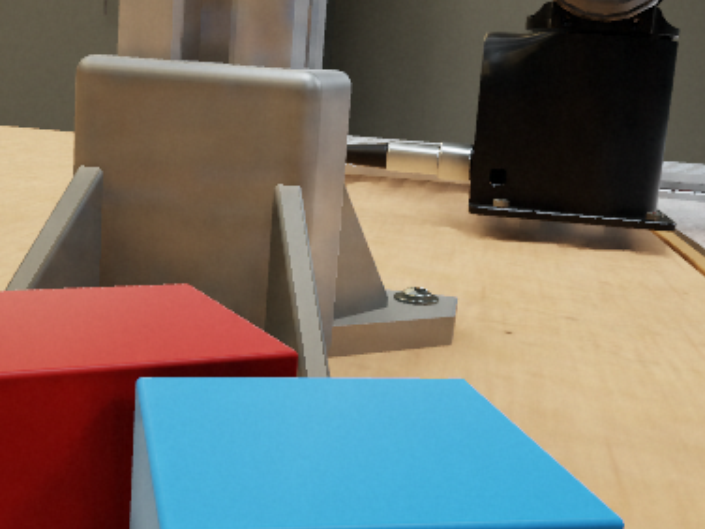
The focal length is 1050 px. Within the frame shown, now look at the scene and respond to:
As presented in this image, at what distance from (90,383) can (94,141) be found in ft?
0.367

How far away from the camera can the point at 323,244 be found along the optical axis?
9.54 inches

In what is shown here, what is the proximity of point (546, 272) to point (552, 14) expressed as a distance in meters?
0.131

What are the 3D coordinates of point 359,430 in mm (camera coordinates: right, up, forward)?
(1, -17, 107)

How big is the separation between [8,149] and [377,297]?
19.64 inches

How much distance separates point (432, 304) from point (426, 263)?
4.51 inches

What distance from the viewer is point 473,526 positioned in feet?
0.288

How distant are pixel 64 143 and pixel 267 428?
72.3cm

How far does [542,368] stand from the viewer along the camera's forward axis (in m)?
0.284

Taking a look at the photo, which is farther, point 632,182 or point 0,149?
point 0,149

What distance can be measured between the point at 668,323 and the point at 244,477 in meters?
0.281

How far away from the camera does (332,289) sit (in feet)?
0.877

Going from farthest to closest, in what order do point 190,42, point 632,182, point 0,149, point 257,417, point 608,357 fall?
point 0,149, point 632,182, point 608,357, point 190,42, point 257,417

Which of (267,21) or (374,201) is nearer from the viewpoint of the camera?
(267,21)

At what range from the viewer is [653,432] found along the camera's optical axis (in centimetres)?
24.0

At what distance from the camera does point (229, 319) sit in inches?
5.78

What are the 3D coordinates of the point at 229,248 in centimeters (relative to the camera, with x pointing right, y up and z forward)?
(-2.6, 0.3, 22.3)

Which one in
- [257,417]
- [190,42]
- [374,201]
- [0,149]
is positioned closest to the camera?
[257,417]

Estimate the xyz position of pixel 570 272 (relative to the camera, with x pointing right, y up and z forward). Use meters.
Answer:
(0.088, -0.003, 0.426)

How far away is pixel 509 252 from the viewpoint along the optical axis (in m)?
0.463

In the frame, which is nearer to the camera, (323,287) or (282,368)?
(282,368)

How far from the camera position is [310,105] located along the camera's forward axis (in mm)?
216

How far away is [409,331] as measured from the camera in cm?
29.0
